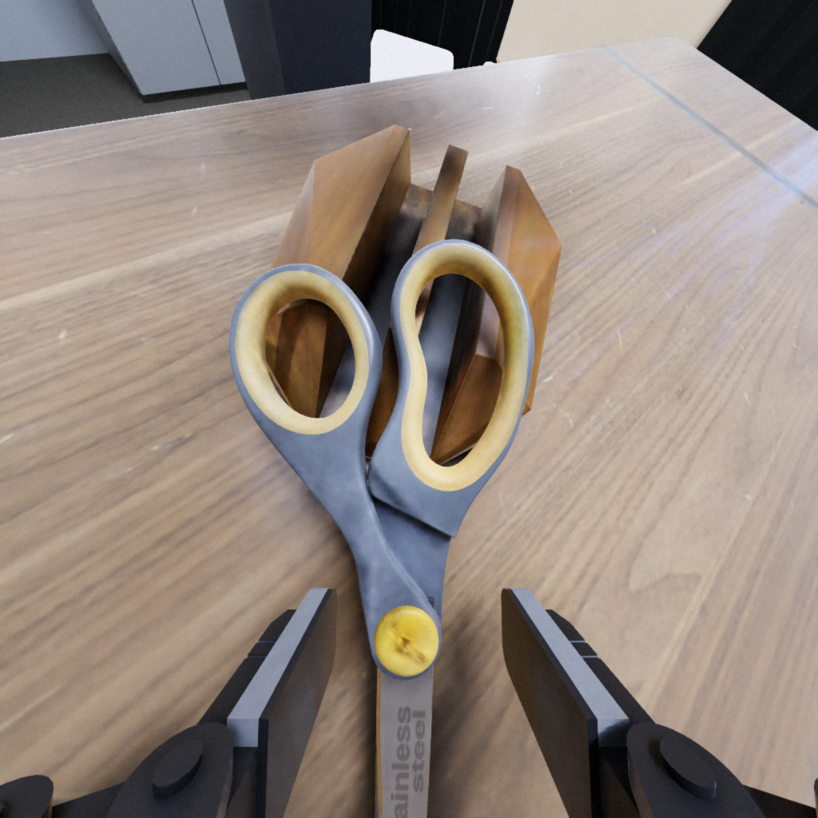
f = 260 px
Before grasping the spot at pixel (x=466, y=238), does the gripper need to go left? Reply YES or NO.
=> NO.
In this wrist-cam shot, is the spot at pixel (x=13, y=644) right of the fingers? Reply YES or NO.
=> NO.
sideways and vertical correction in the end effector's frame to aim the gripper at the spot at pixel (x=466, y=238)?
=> 3.2 centimetres right / 17.0 centimetres up.
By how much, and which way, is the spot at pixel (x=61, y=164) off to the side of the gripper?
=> 18.8 centimetres left.
